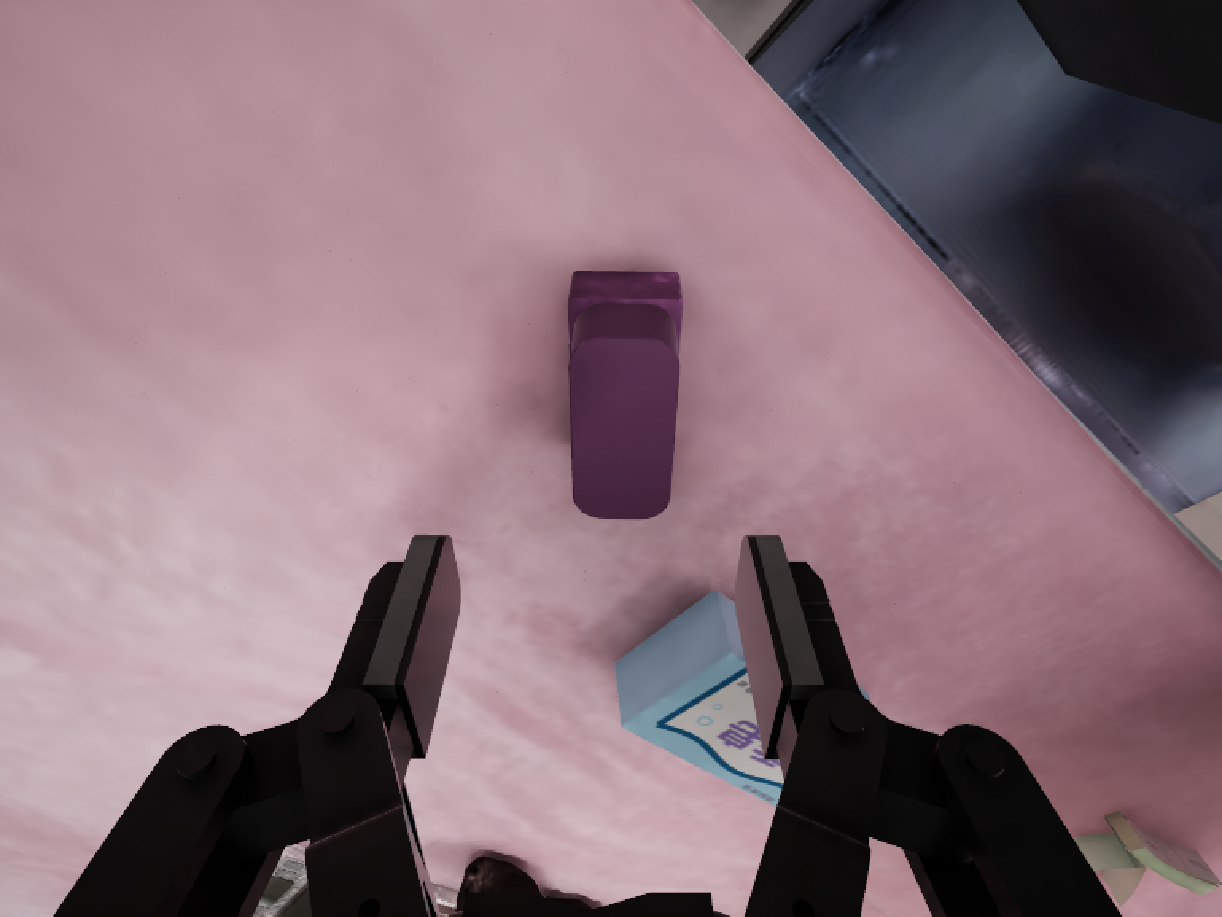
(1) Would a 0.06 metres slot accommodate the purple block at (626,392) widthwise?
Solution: yes
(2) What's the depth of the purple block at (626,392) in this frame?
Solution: 183 millimetres
